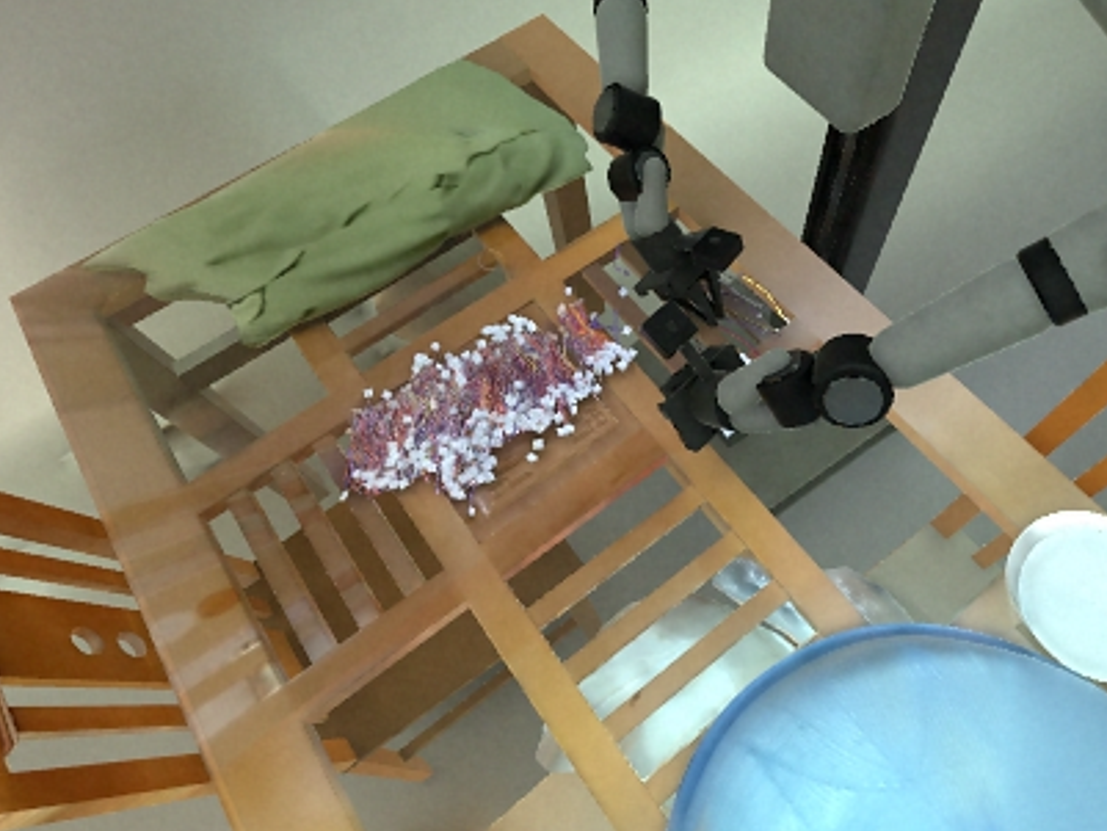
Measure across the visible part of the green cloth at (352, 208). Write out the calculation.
True span: about 56.4 cm
Opposite edges: (183, 300), (544, 105)
Span in the image = sqrt((544 - 183)^2 + (300 - 105)^2) = 410 px
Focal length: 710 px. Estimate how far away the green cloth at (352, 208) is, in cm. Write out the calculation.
Distance = focal length * true span / span in the image = 710 * 56.4 / 410 = 97.7 cm
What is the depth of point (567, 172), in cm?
100.7
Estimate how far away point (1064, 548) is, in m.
0.725
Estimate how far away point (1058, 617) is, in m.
0.697
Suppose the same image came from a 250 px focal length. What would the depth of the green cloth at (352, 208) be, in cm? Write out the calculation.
Distance = focal length * true span / span in the image = 250 * 56.4 / 410 = 34.4 cm
